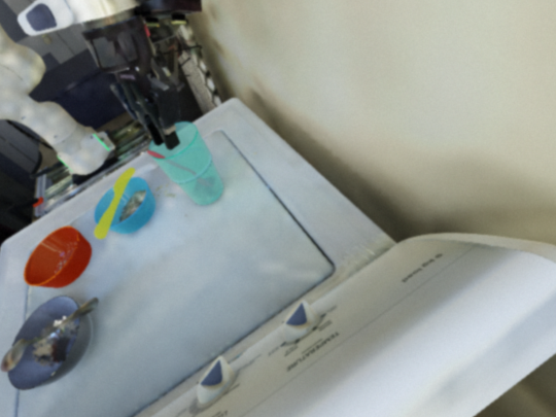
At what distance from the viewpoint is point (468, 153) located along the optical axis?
0.29 m

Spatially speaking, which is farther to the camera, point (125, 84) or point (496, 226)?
point (125, 84)

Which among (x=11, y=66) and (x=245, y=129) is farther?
(x=11, y=66)

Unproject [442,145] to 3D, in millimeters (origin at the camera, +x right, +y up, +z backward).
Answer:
(165, 67, -312)

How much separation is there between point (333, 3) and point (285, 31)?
0.14 meters

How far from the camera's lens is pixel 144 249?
1.661 feet

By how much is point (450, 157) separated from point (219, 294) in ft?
1.12

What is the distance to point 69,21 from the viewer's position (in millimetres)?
276

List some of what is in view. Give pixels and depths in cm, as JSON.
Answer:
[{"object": "silver spoon", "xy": [15, 352], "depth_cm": 37.4}, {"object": "orange bowl", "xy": [65, 258], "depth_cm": 54.8}, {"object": "blue bowl", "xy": [146, 215], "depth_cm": 52.6}, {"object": "small washer knob", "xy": [299, 317], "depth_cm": 28.3}]

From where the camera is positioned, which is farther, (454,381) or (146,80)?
(146,80)

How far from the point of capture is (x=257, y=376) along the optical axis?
0.25 meters

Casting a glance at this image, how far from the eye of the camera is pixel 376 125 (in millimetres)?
386

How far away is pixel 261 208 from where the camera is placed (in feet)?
1.64

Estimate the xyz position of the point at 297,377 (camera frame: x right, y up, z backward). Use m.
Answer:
(0.011, -0.120, -0.218)

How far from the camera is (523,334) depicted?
178 millimetres

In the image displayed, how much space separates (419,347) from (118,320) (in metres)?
0.43

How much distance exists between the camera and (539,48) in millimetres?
191

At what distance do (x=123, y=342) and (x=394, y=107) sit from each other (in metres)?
0.49
